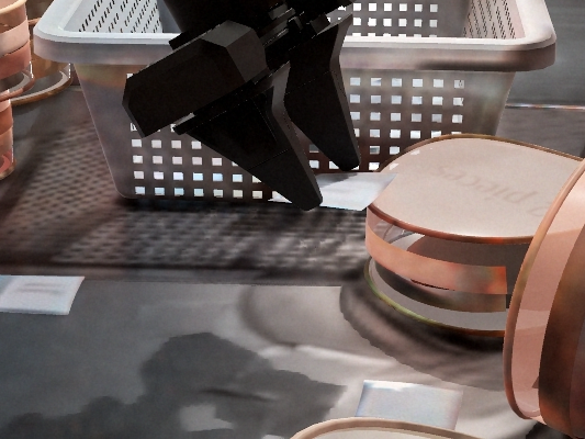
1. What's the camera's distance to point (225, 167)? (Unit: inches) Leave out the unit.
41.7
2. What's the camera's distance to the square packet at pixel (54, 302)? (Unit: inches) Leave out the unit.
36.8
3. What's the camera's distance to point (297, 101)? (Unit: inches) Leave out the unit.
34.7
